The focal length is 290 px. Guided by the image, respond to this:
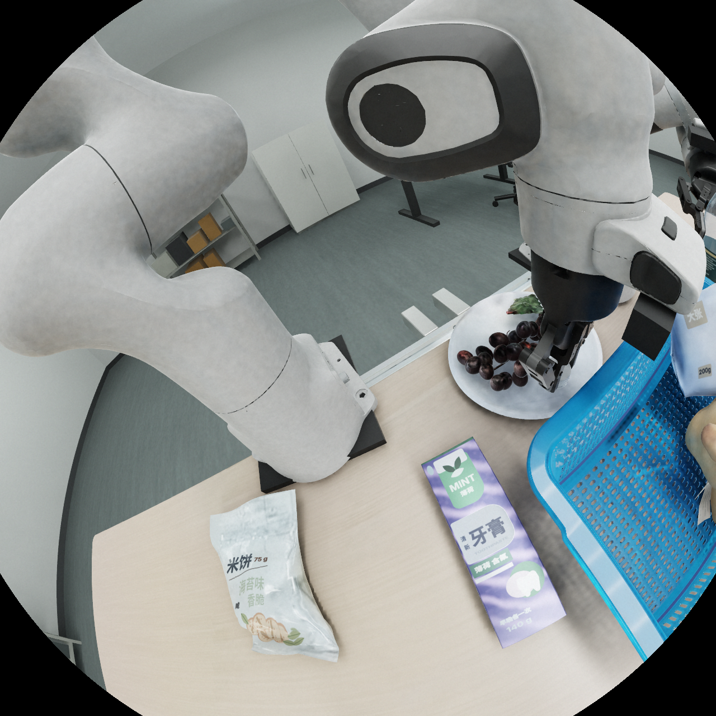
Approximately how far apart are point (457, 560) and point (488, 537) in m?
0.053

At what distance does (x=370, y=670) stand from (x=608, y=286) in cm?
36.7

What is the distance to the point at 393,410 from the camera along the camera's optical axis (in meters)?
0.347

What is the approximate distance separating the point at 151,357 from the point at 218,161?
149 millimetres

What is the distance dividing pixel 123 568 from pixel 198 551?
0.241m

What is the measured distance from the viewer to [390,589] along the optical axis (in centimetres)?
21.2

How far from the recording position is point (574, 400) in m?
0.166

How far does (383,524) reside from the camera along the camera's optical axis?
26.0 centimetres

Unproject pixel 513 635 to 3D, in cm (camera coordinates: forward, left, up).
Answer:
(12.0, -11.6, -20.7)

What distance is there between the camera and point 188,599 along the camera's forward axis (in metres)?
0.249

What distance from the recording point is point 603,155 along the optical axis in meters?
0.069

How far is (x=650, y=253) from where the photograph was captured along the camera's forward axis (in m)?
0.079

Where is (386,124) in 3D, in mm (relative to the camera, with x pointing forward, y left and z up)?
(99, -13, 105)

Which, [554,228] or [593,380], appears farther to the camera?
[593,380]

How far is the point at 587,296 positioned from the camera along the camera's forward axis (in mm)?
136

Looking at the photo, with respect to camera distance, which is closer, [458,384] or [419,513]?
[419,513]

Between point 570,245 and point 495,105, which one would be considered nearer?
point 495,105
